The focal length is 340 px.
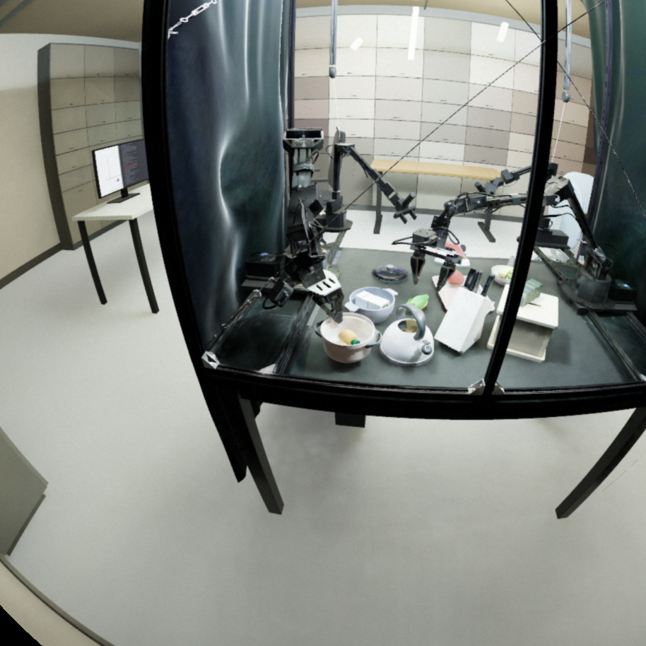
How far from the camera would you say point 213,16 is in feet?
1.591

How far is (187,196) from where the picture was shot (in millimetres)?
602

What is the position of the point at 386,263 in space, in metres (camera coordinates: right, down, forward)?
(0.225, -0.207, 1.169)

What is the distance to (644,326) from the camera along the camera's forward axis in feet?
2.347

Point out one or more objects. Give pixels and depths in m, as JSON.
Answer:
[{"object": "white kettle", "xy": [400, 342], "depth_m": 0.717}, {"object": "knife block", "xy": [469, 312], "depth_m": 0.719}, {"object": "pot", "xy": [331, 333], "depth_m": 0.780}]

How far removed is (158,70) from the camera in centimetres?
39.2

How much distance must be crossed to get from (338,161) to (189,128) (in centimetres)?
87.4

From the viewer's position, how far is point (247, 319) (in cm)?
91.4

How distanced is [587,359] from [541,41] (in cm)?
73.5

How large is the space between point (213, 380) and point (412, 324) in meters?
0.481

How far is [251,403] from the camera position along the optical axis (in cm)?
121.3

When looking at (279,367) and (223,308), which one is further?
(223,308)

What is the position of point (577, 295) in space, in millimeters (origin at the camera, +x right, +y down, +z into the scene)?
(801, -59, 862)

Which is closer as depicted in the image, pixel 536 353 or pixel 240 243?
pixel 536 353

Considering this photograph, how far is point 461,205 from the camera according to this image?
80.1 cm

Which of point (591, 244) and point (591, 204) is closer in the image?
point (591, 244)

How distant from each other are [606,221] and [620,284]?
26.3 cm

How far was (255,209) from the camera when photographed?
40.76 inches
